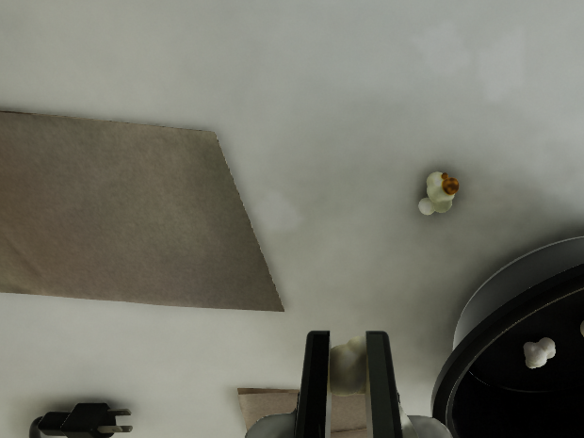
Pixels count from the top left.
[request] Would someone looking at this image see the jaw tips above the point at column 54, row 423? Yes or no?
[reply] Yes.
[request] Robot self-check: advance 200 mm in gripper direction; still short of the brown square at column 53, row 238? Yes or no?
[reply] No
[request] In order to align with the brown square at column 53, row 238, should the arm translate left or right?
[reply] Hmm, left.
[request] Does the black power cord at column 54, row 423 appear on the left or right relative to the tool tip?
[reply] Left, as far as I can tell.
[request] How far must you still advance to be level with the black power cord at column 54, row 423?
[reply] Estimated 69 mm.
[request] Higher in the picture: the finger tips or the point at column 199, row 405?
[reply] In the picture, the finger tips appear higher than the point at column 199, row 405.
